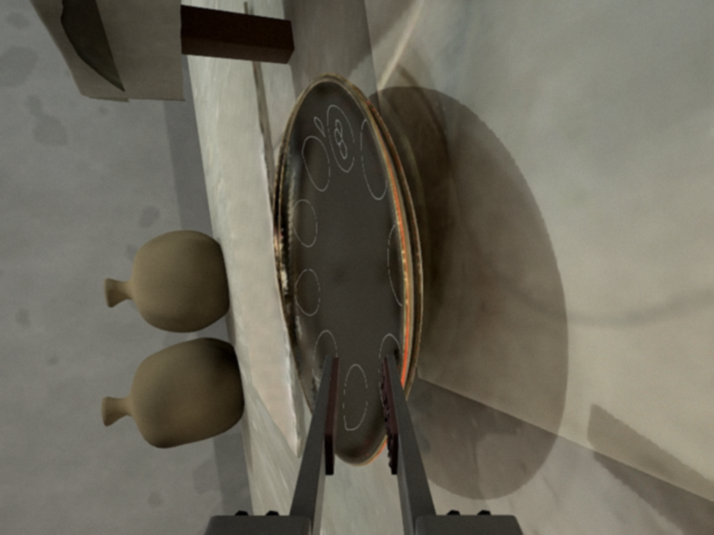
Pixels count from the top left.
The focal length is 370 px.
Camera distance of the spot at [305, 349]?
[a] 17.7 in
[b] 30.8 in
a
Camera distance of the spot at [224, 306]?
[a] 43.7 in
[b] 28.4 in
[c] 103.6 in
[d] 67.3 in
d
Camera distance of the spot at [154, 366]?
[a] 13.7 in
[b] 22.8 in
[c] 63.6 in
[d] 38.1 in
c
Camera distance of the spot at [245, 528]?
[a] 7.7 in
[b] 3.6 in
b
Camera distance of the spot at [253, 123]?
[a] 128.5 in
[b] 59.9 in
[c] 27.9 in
c
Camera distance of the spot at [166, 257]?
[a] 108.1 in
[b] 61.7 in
b
